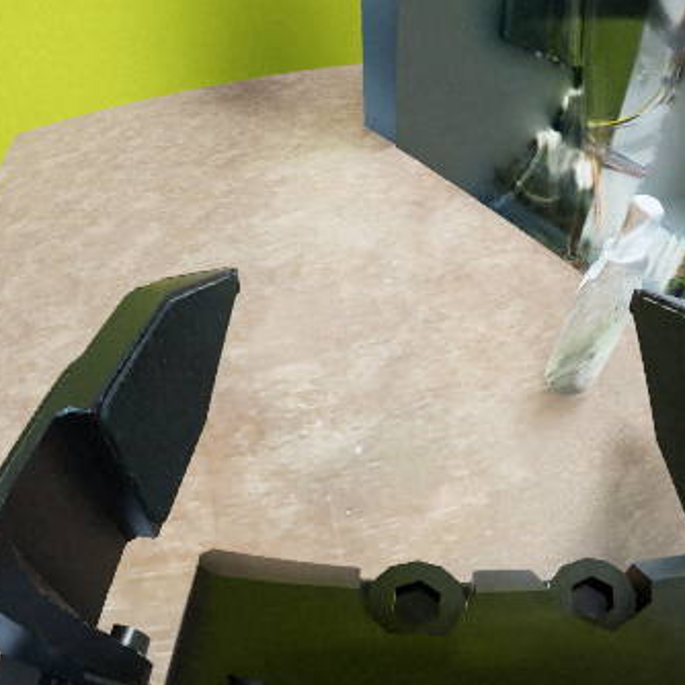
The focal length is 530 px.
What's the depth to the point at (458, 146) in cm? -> The z-distance from the camera to the point at (458, 146) is 35.3 cm.
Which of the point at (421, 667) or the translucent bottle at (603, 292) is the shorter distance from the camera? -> When the point at (421, 667) and the translucent bottle at (603, 292) are compared by distance to the camera, the closer is the point at (421, 667).
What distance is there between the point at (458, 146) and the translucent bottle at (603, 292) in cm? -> The estimated distance from the translucent bottle at (603, 292) to the point at (458, 146) is 19.1 cm.
